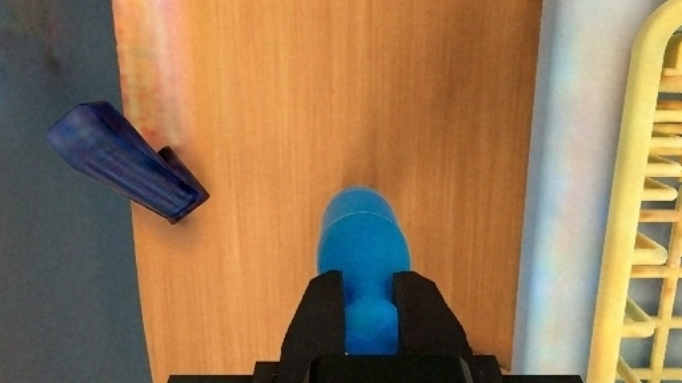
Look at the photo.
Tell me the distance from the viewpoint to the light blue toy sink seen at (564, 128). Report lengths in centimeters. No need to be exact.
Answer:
Around 17 centimeters.
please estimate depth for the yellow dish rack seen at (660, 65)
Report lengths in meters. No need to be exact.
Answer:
Estimated at 0.16 meters.
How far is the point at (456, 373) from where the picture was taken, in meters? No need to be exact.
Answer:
Approximately 0.09 meters.
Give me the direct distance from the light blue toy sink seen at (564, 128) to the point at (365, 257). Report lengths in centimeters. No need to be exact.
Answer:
Just about 7 centimeters.
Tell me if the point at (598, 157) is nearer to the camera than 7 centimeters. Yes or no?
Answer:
no
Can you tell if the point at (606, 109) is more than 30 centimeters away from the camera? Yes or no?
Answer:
no
